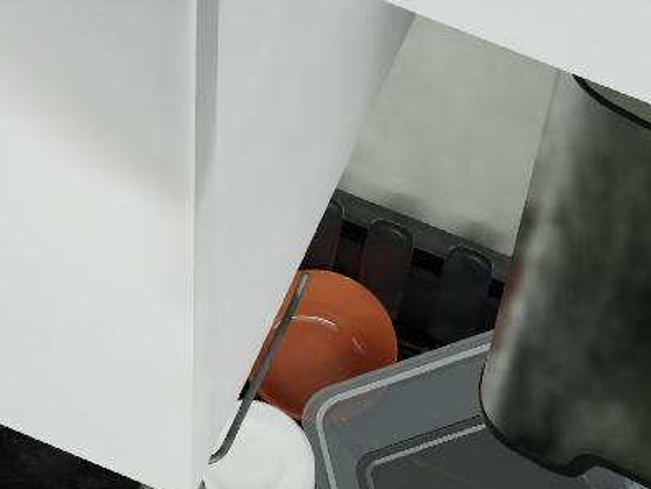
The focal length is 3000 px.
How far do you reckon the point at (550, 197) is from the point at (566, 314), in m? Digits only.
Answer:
0.09
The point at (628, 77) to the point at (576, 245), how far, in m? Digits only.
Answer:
0.41
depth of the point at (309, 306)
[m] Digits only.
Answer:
1.75
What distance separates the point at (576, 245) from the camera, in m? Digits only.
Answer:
1.24
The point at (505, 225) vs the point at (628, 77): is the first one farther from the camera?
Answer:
Yes
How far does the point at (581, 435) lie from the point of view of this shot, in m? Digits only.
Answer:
1.40
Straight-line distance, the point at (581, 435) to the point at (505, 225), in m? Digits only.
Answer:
0.32
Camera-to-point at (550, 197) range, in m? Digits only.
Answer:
1.22
